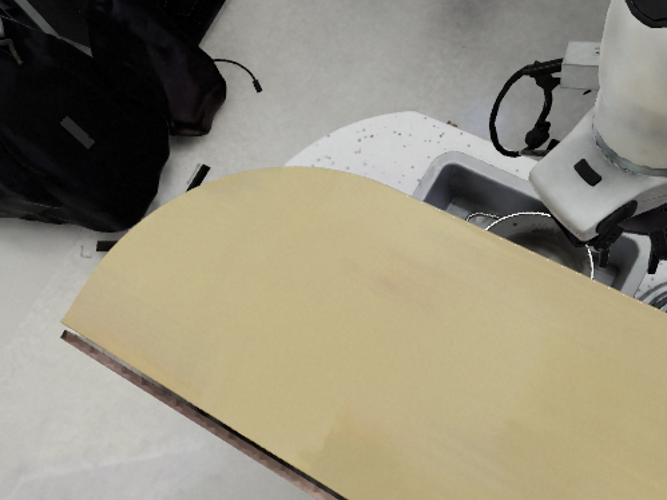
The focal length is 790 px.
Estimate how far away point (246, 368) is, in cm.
41.5
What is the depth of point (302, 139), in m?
1.573
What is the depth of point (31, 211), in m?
1.586
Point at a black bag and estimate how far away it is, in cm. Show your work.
Location: (169, 60)
Opposite edges: (113, 86), (177, 26)
Span in pixels = √((177 - 113)² + (86 - 26)²) = 88 px
Real span ≈ 16.3 cm
Depth = focal length · real span / span in pixels = 790 · 16.3 / 88 = 146.3 cm
